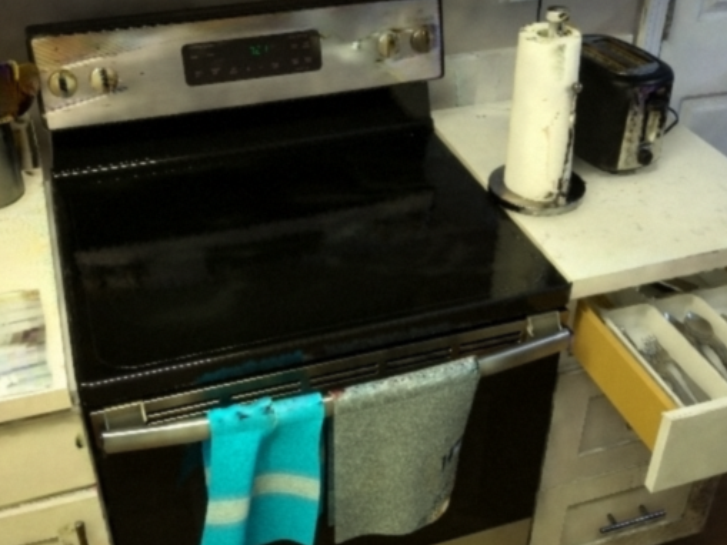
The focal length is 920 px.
Is the drawer located at x=687, y=445 in front of the paper towel holder located at x=577, y=184, as seen from the camera? Answer: Yes
distance from camera to the speckled towel located at x=400, y=490? Tell me briefly. Answer: Approximately 5 feet.
Looking at this photo, what's the depth of pixel x=304, y=304? Tell me briefly. Answer: About 5 feet.
what is distance between the paper towel holder located at x=577, y=184 and pixel x=12, y=278
Tell me briefly. Answer: Around 3 feet, point to point.
Distance of pixel x=134, y=494 from the lens? Tell me briefly. Answer: Looks like 5 feet.
Distance of pixel x=457, y=365 from the lens? Tell me briefly. Answer: It's roughly 5 feet from the lens.
Guess how far pixel x=290, y=470 is from the lens. Tell me briefly. Answer: Estimated at 4 feet.
Looking at this photo, what's the depth of pixel x=12, y=278? Tell me briefly. Answer: 5 feet or so.
